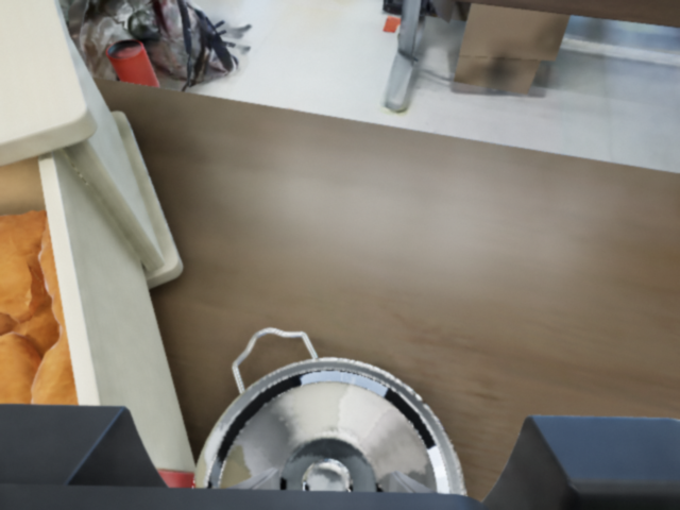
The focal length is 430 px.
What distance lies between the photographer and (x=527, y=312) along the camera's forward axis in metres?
0.230

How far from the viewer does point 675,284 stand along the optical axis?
0.787 ft

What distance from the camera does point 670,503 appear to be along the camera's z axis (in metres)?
0.041

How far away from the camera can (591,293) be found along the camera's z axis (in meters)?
0.237

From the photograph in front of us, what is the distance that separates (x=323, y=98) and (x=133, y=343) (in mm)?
1393

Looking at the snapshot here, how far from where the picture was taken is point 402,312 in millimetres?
230

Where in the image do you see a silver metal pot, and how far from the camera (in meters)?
[296,333], 0.197 meters

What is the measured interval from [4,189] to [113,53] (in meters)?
1.257

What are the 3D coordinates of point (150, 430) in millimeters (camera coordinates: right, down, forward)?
(-65, 60, 148)

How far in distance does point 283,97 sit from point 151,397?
1.413 m

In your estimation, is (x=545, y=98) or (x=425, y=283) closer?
(x=425, y=283)

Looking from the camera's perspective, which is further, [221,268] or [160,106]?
[160,106]

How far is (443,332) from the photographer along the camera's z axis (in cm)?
22.4

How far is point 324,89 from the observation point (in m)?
1.468

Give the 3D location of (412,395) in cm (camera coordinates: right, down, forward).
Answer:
(2.9, 5.6, 17.4)

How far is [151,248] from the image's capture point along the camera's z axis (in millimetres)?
220

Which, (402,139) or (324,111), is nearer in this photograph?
(402,139)

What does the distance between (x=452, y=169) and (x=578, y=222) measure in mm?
83
